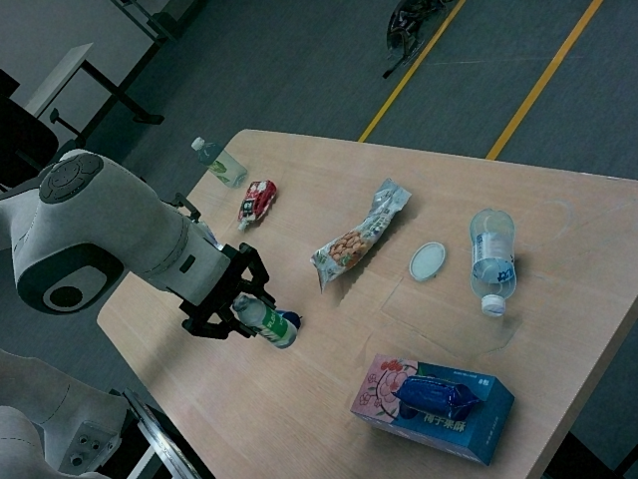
**Question:** checking depth order, the clear bottle at pixel (498, 280) or the red jelly drink pouch at pixel (255, 201) nearer the camera?
**Answer:** the clear bottle

**Question:** Is distance camera to the white round disc at pixel (425, 258) smaller than 69 cm? (Y/N)
**Answer:** N

**Question:** Looking at this photo, would you say the silver snack bag at pixel (368, 233) is nearer to the camera than the spot at (121, 423)? (Y/N)
**Answer:** Y

